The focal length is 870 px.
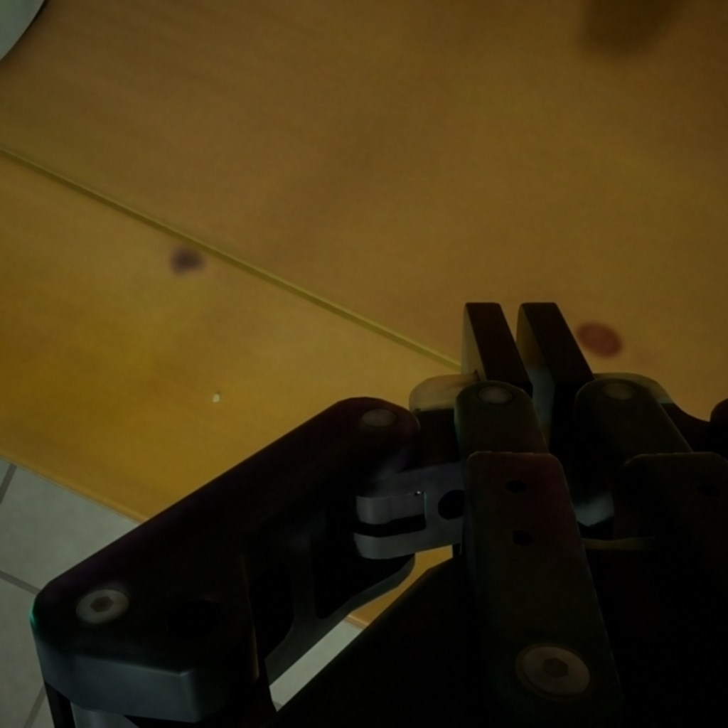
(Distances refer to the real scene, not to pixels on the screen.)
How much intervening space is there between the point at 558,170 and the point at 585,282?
0.034 metres

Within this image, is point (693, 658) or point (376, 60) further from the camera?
point (376, 60)

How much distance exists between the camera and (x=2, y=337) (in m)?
0.266

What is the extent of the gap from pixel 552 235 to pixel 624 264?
23 millimetres

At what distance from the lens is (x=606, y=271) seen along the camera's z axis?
0.258 m

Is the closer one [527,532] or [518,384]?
[527,532]

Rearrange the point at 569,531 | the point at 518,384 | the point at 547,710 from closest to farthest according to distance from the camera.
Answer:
the point at 547,710 → the point at 569,531 → the point at 518,384

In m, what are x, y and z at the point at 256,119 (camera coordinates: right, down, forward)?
(-0.032, -0.072, 0.258)

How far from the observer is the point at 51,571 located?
46.64 inches

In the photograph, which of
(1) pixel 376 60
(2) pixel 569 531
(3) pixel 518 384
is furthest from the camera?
(1) pixel 376 60

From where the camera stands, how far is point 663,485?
0.101 meters

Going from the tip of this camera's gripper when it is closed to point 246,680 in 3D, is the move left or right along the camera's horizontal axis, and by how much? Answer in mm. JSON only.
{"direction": "left", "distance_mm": 40}

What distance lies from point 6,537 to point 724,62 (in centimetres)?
114.7

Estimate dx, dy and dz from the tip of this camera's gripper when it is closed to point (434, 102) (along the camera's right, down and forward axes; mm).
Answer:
(-7, -73, 82)

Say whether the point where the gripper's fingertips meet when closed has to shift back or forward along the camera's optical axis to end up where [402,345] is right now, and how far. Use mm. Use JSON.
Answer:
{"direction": "forward", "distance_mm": 88}

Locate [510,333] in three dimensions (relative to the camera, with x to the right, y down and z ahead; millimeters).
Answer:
(26, -5, 155)

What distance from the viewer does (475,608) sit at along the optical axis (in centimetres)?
8.6

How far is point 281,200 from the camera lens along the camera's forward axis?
0.259 metres

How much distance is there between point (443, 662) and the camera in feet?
0.278

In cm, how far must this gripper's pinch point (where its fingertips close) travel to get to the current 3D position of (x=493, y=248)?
9.0

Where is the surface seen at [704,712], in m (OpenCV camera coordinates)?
(0.031, 0.031, 0.079)

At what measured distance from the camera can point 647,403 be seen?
12.6 cm

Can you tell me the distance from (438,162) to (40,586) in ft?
3.609

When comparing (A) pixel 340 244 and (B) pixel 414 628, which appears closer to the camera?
(B) pixel 414 628

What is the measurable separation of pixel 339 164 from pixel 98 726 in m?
0.194

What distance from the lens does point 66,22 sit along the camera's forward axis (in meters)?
0.257

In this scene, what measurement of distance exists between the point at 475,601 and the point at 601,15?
214 mm
